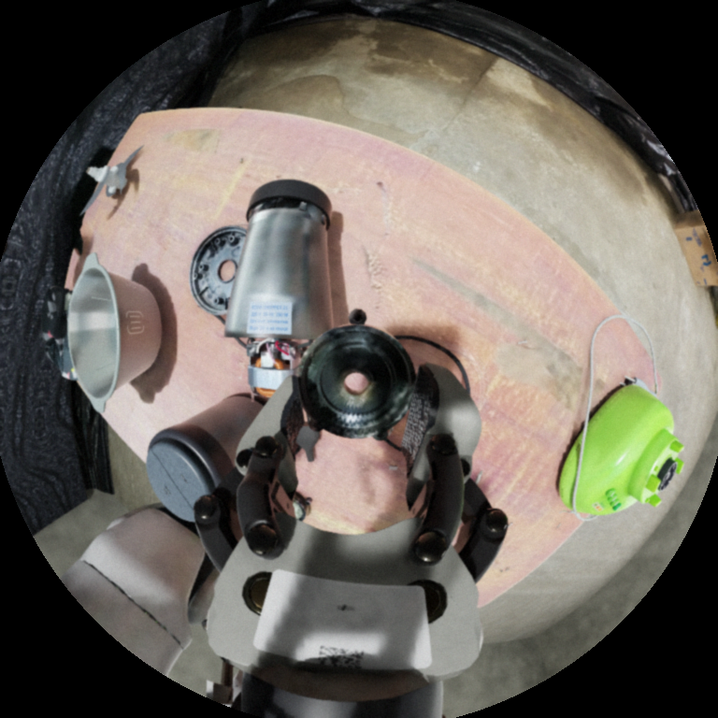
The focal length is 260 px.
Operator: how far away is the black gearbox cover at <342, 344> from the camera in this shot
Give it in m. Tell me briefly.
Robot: 0.123 metres or so.
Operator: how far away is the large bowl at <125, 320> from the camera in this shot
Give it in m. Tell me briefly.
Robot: 0.201 metres or so.
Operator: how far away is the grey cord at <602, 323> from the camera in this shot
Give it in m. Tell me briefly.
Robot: 0.228 metres or so.
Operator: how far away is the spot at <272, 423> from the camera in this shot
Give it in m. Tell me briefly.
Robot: 0.095 metres or so.
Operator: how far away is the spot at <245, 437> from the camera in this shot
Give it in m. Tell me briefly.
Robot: 0.090 metres or so.
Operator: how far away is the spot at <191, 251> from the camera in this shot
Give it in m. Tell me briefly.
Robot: 0.263 metres or so.
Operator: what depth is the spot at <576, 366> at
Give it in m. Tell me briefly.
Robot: Approximately 0.246 metres.
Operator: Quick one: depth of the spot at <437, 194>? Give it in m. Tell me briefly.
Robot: Estimated at 0.231 metres.
